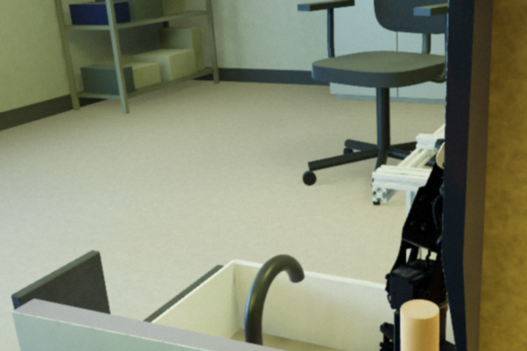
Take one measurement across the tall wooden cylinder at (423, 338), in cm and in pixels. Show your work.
True size ≈ 2.9 cm
Opposite edges: (400, 338), (439, 338)
Apparent size = 439 − 400 = 39 px
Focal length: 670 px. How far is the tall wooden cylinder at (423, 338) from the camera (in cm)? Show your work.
Depth = focal length × true size ÷ apparent size = 670 × 2.9 ÷ 39 = 49.8 cm
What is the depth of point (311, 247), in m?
2.13
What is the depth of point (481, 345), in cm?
41.6
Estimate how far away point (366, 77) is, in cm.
237.1
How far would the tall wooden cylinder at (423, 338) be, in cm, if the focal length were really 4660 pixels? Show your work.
Depth = focal length × true size ÷ apparent size = 4660 × 2.9 ÷ 39 = 346.5 cm
